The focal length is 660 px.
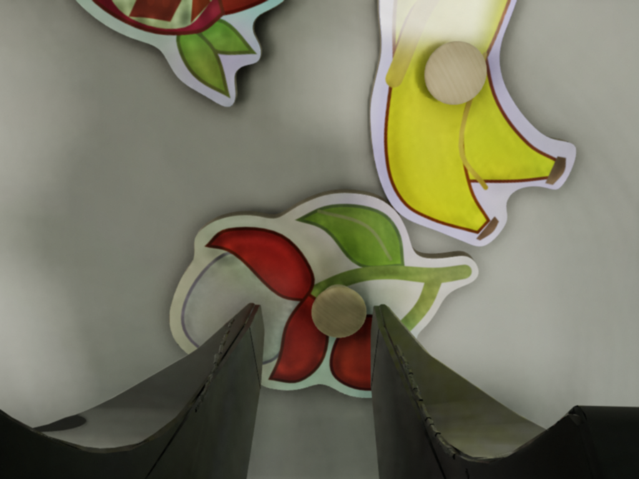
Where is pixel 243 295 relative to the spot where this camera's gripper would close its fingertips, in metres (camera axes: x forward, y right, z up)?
(0.019, -0.018, -0.001)

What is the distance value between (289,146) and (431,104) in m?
0.034

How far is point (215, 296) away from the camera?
164mm

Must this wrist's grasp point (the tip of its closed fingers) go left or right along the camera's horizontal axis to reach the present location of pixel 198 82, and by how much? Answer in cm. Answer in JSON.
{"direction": "left", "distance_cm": 2.6}

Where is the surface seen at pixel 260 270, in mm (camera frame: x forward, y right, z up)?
(162, -14, -8)

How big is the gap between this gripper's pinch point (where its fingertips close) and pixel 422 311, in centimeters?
3.4

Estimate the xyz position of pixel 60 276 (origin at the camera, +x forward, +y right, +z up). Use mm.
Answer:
(166, -65, -9)

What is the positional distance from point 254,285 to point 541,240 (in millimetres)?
72

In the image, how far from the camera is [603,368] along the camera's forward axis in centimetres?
17.5

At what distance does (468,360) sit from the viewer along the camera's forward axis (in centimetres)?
17.4

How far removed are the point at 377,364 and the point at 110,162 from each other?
0.079 meters

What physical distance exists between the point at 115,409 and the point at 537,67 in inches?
4.63

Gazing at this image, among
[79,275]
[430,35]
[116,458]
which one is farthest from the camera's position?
[79,275]

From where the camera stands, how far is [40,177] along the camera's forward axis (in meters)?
0.158

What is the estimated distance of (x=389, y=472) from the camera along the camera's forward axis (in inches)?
4.53

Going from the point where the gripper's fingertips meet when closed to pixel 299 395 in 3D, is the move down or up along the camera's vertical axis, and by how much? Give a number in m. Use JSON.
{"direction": "down", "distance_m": 0.029}

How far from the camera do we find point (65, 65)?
0.150m

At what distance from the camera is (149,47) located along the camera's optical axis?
149 millimetres

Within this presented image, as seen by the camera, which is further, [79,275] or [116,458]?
[79,275]

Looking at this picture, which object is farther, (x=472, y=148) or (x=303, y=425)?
(x=303, y=425)

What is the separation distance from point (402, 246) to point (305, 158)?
0.032 meters

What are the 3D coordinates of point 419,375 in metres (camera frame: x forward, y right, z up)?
(0.099, 0.015, -0.020)

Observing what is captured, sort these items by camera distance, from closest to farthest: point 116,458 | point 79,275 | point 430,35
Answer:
point 116,458 → point 430,35 → point 79,275

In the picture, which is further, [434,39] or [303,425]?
[303,425]

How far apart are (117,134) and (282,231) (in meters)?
0.045

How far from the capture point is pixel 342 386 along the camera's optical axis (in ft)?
0.566

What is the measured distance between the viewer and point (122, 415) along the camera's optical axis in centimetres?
8.2
